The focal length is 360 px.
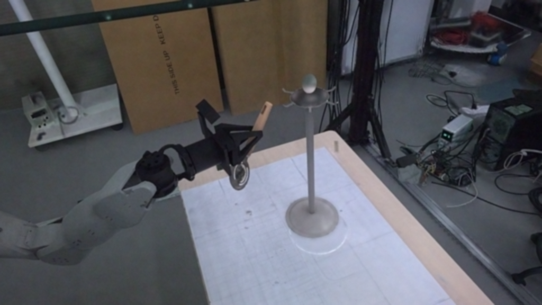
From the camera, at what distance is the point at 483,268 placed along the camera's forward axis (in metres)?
1.51

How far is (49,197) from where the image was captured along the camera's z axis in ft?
6.72

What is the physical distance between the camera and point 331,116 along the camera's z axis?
1895 millimetres

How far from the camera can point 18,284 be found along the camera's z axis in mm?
1626

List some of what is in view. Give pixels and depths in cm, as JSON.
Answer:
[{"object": "utensil stand", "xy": [320, 220], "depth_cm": 96.6}]

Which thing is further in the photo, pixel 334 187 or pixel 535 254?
pixel 535 254

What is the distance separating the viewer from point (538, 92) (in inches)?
72.20

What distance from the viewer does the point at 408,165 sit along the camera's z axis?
1970 millimetres

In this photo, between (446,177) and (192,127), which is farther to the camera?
(192,127)

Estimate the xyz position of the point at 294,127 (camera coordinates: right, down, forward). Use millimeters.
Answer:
(153, -164, 2388)

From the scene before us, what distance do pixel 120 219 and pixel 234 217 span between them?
37.7 cm

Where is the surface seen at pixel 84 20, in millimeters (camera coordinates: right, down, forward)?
(-675, -479, 1301)

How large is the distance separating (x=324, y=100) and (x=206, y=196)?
523mm

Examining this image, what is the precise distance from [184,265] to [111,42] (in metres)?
1.33

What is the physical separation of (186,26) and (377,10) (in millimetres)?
1120

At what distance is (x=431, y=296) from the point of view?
799 millimetres

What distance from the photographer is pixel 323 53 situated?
2.48m

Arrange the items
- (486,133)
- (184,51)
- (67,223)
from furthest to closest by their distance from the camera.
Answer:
(184,51) > (486,133) > (67,223)
